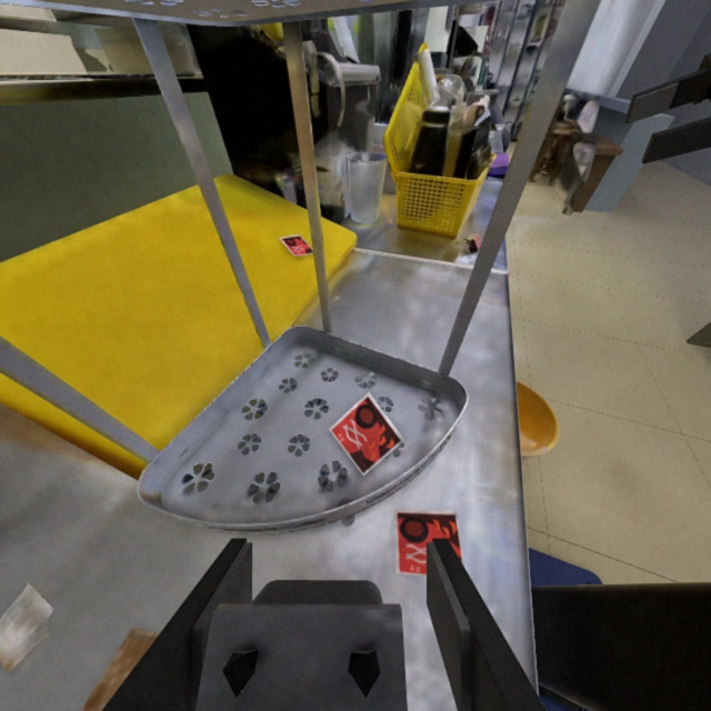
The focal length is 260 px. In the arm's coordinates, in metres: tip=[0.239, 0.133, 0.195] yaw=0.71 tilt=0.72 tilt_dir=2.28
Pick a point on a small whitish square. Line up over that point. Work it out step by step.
Small whitish square: at (14, 634)
Spot straight below the gripper: (348, 581)
Error right in the image ~ -0.250 m
Error up in the image ~ -0.029 m
Image right, in the arm's axes = (cos(yaw), sin(yaw)) = (cos(0.71), sin(0.71)) = (0.758, 0.652)
Image up, in the arm's axes = (-sin(yaw), cos(yaw)) = (-0.652, 0.758)
Move = error right * image right + error up * image up = -0.250 * (0.758, 0.652) + (-0.029) * (-0.652, 0.758) = (-0.171, -0.185) m
Goal = tip + move = (0.239, 0.133) + (-0.171, -0.185) = (0.068, -0.052) m
Length of the move = sqrt((-0.171)**2 + (-0.185)**2) = 0.252 m
Lined up before moving (within 0.02 m)? 0.252 >= 0.02, so no
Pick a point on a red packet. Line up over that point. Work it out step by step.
Red packet: at (360, 434)
Spot straight below the gripper: (348, 581)
Error right in the image ~ 0.011 m
Error up in the image ~ 0.111 m
Image right, in the arm's axes = (cos(yaw), sin(yaw)) = (cos(0.71), sin(0.71)) = (0.758, 0.652)
Image up, in the arm's axes = (-sin(yaw), cos(yaw)) = (-0.652, 0.758)
Move = error right * image right + error up * image up = 0.011 * (0.758, 0.652) + 0.111 * (-0.652, 0.758) = (-0.064, 0.091) m
Goal = tip + move = (0.239, 0.133) + (-0.064, 0.091) = (0.175, 0.224) m
Length of the move = sqrt((-0.064)**2 + 0.091**2) = 0.111 m
Lined up before moving (within 0.02 m)? 0.111 >= 0.02, so no
